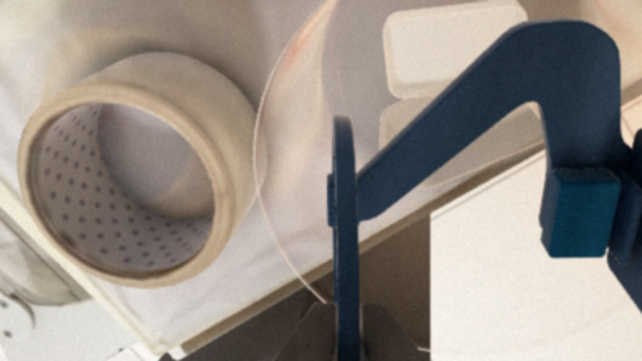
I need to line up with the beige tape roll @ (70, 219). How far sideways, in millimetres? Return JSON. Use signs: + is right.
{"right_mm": -118}
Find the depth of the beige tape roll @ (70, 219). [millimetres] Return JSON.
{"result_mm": 272}
